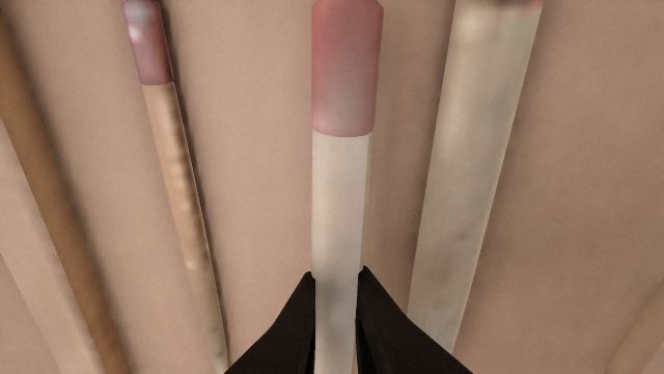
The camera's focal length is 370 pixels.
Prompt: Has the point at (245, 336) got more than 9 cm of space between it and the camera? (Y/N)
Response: Y

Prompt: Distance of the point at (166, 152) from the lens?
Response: I'd estimate 12.2 cm.

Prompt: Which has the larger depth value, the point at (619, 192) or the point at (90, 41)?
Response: The farther one is the point at (619, 192).

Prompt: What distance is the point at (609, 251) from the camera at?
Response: 15.8 cm.

